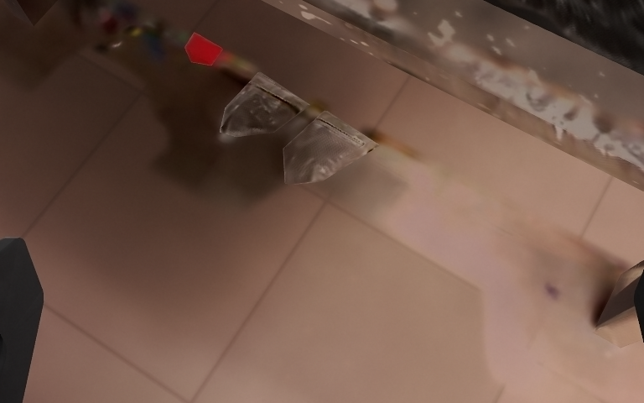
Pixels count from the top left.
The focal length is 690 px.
what depth is point x=28, y=264 at
Roughly 10.9 cm.
How far into the scene is point x=26, y=251, counting from the camera?
Roughly 10.8 cm.
What distance is point x=4, y=336 from the camera at?
Roughly 10.1 cm.
How far back from the lens is point x=13, y=267?
Roughly 10.4 cm.
Find the depth of point x=1, y=246.
Roughly 10.2 cm.
So how far away from us is point x=4, y=262 in this picture?
Roughly 10.1 cm.
Let me know the depth of point x=5, y=373.
Roughly 10.1 cm.
